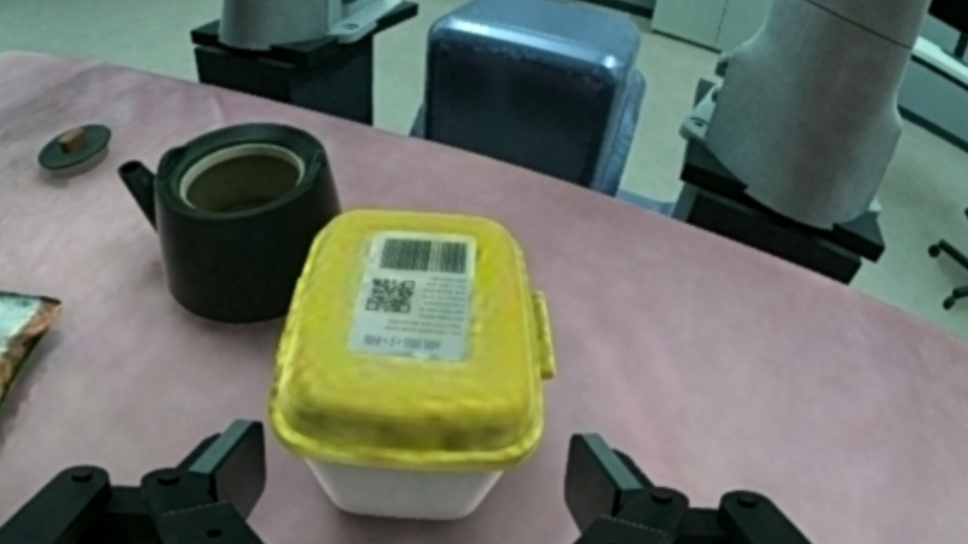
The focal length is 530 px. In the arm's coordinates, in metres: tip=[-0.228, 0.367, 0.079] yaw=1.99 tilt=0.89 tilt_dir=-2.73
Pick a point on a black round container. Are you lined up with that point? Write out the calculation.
Black round container: pixel (246, 182)
Where the gripper would land if lowered straight down: (412, 505)
Gap right in the image ≈ -0.101 m
Gap up in the image ≈ 0.167 m
Image right, in the arm's axes = (cos(yaw), sin(yaw)) = (cos(1.99), sin(1.99)) = (-0.407, 0.913)
Image up, in the arm's axes = (-sin(yaw), cos(yaw)) = (-0.913, -0.407)
Move = gap right * image right + gap up * image up = -0.101 * (-0.407, 0.913) + 0.167 * (-0.913, -0.407) = (-0.111, -0.160) m
Target = tip + move = (-0.228, 0.367) + (-0.111, -0.160) = (-0.339, 0.207) m
Distance to move = sqrt((-0.111)^2 + (-0.160)^2) = 0.195 m
Lined up (within 0.02 m)? 0.195 >= 0.02, so no
